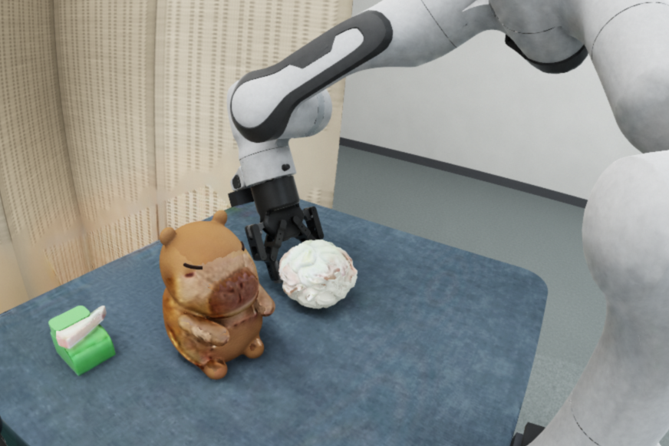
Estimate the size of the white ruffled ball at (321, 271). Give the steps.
Actual size ≈ 11.9 cm
Endpoints: (283, 290), (350, 257)
Size in the image = sqrt((350 - 283)^2 + (290 - 257)^2) = 75 px
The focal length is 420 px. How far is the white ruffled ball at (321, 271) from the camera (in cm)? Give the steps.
Distance = focal length * actual size / size in the image = 420 * 11.9 / 75 = 66.6 cm
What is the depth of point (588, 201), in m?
0.24
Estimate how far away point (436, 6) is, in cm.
48.0
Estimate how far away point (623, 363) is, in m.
0.24
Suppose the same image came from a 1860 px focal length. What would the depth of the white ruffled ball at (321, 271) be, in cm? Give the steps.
Distance = focal length * actual size / size in the image = 1860 * 11.9 / 75 = 295.1 cm
